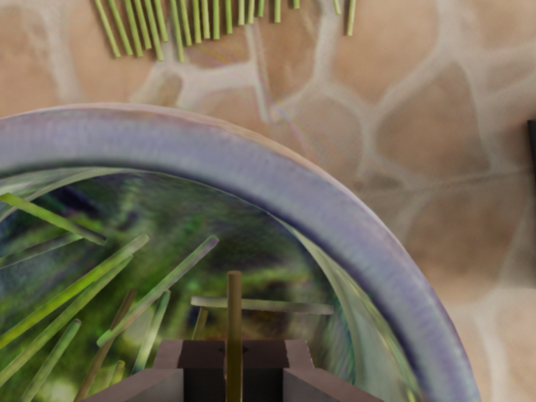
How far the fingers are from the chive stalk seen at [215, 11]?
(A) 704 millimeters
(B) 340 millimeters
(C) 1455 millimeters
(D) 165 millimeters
(B) 340 millimeters

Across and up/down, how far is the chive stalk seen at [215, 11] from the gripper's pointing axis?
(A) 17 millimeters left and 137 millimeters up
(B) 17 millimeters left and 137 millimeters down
(A) 17 millimeters left and 137 millimeters up

